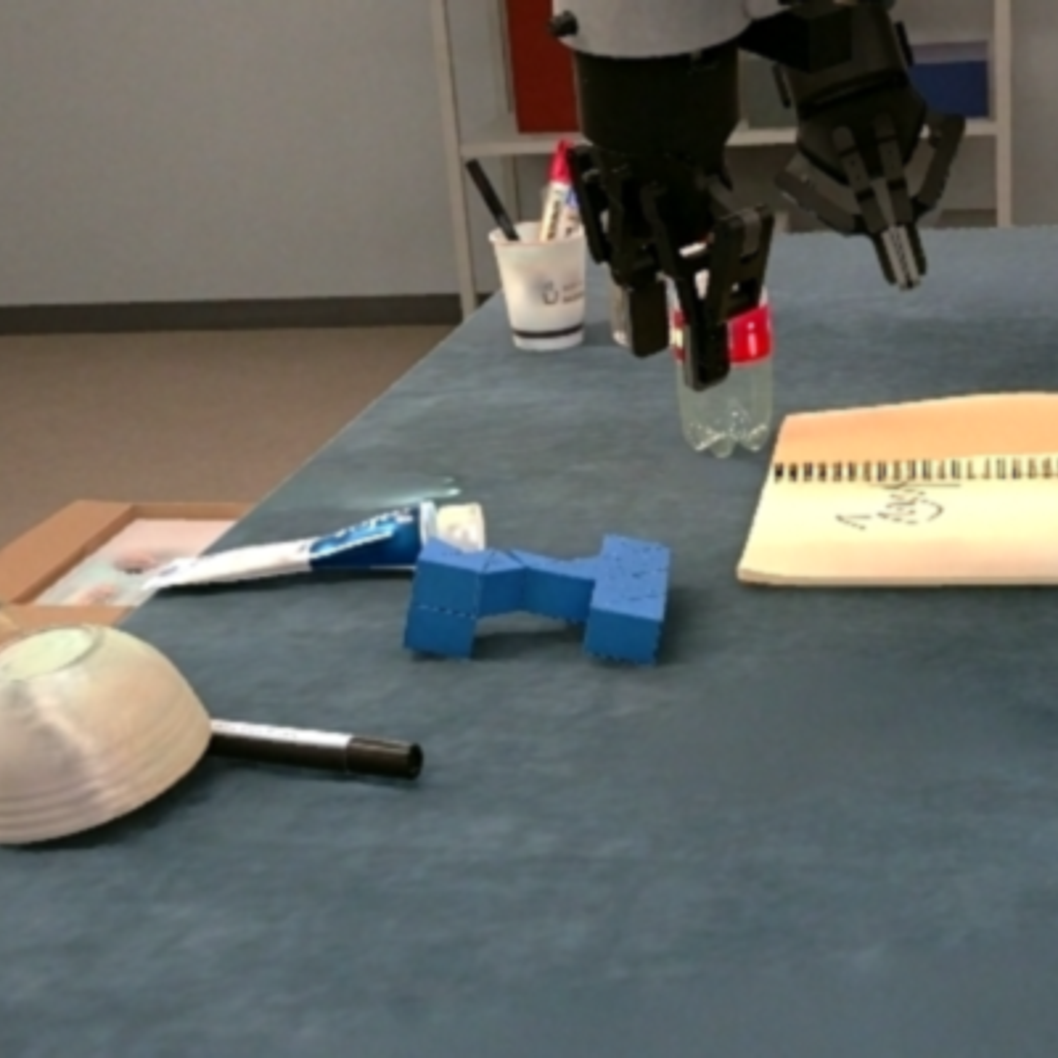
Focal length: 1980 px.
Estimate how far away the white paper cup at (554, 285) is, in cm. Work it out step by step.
Actual size ≈ 5.9 cm
Edge pixels: (503, 285), (583, 285)
Size in pixels = 583 − 503 = 80 px
Depth = focal length × actual size ÷ size in pixels = 1980 × 5.9 ÷ 80 = 146.0 cm
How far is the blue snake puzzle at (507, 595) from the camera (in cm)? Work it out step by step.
Actual size ≈ 11.9 cm
Edge pixels: (412, 592), (665, 600)
Size in pixels = √((665 − 412)² + (600 − 592)²) = 253 px
Depth = focal length × actual size ÷ size in pixels = 1980 × 11.9 ÷ 253 = 93.1 cm
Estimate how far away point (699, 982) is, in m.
0.667
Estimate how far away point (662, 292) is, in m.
0.984
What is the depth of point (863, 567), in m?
0.992
